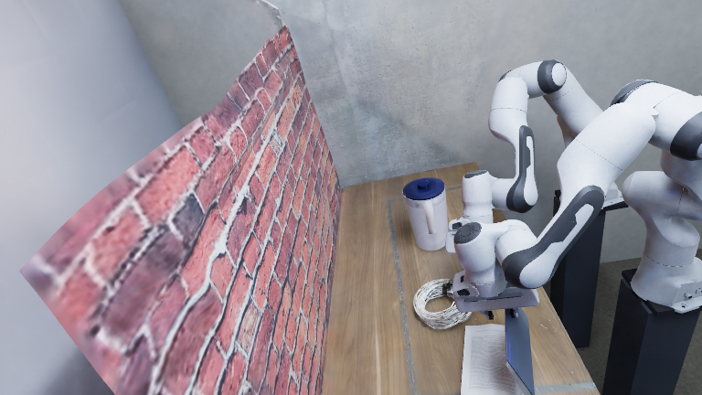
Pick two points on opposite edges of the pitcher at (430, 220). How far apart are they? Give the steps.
Actual size ≈ 13.7 cm
Endpoints: (411, 223), (446, 218)
Size in the image = √((446 - 411)² + (223 - 218)²) = 35 px
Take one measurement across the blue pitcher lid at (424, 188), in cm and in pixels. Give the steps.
Actual size ≈ 15.5 cm
Endpoints: (403, 188), (444, 188)
Size in the image = 444 - 403 = 41 px
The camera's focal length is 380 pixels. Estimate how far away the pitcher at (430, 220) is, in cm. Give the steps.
Depth = focal length · actual size / size in the image = 380 · 13.7 / 35 = 148.7 cm
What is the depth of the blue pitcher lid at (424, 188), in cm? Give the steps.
Depth = focal length · actual size / size in the image = 380 · 15.5 / 41 = 143.7 cm
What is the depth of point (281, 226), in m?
1.101
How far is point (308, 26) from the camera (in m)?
1.737
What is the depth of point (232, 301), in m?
0.743
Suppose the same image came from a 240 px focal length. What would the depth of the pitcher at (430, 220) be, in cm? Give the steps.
Depth = focal length · actual size / size in the image = 240 · 13.7 / 35 = 93.9 cm
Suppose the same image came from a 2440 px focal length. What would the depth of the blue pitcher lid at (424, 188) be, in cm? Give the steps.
Depth = focal length · actual size / size in the image = 2440 · 15.5 / 41 = 922.4 cm
